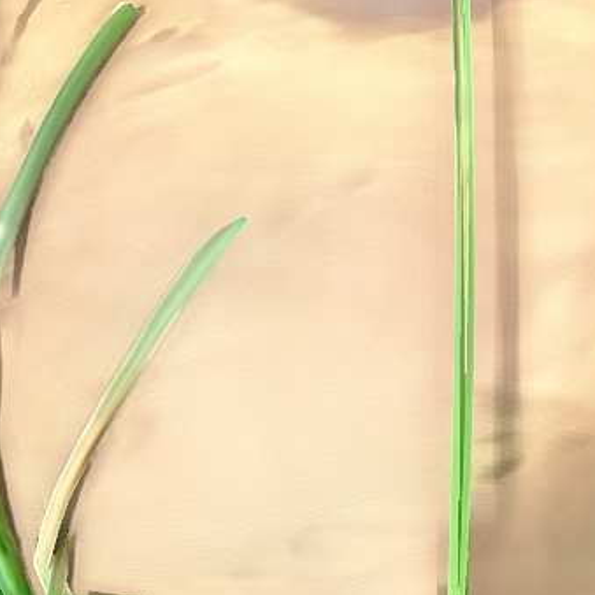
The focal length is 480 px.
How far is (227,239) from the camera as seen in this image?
0.130 metres

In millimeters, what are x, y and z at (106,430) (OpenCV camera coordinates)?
(-64, 40, 144)

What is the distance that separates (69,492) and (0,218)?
9.4cm

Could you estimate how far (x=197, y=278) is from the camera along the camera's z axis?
0.433 feet

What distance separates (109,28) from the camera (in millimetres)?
134

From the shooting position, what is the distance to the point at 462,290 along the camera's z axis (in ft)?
0.251

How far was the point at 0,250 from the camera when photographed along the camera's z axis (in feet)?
0.466

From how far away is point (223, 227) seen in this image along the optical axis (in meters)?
0.131

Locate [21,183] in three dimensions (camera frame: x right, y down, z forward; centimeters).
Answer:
(-9.5, -4.1, 14.3)

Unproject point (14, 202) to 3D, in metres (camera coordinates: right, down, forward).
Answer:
(-0.097, -0.035, 0.143)

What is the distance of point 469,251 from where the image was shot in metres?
0.068

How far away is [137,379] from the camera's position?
5.52 inches

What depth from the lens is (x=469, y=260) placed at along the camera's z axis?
0.068 metres
